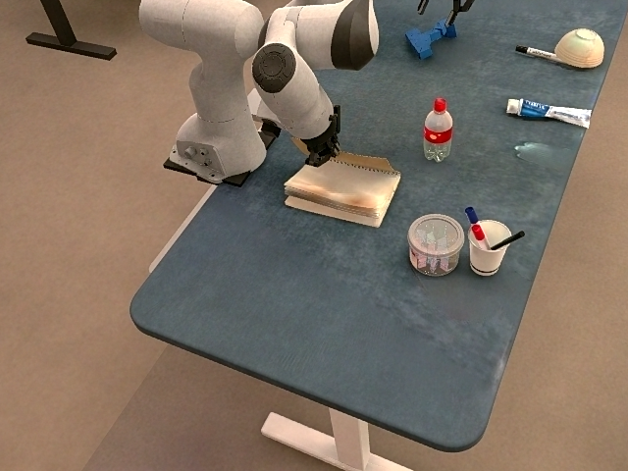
- Looking at this photo, what's the depth of the point at (514, 5) in m? Return JSON.
- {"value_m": 1.70}
- Looking at this photo, what's the depth of the point at (248, 238) in m? Return JSON.
- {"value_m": 1.24}
- Looking at this photo, what's the depth of the point at (496, 311) in m? Return JSON.
- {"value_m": 1.07}
